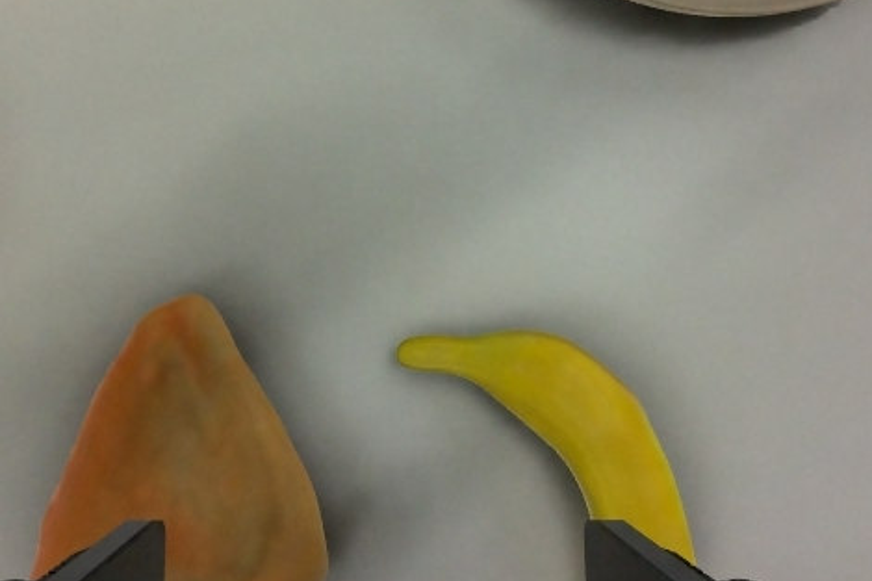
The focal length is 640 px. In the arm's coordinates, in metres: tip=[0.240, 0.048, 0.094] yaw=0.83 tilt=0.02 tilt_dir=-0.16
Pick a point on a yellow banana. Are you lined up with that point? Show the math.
Yellow banana: at (642, 483)
Going straight down, the gripper lands at: (369, 457)
Error right in the picture ≈ 0.089 m
Error up in the picture ≈ -0.001 m
Picture right, in the arm's axes = (cos(yaw), sin(yaw)) = (cos(0.83), sin(0.83)) = (0.675, 0.738)
Picture up, in the arm's axes = (-sin(yaw), cos(yaw)) = (-0.738, 0.675)
Move = error right · picture right + error up · picture up = 0.089 · (0.675, 0.738) + (-0.001) · (-0.738, 0.675) = (0.061, 0.065) m
New position = tip + move = (0.240, 0.048) + (0.061, 0.065) = (0.301, 0.113) m
Length of the move = √(0.061² + 0.065²) = 0.089 m
Lined up (within 0.02 m)? 0.089 ≥ 0.02, so no
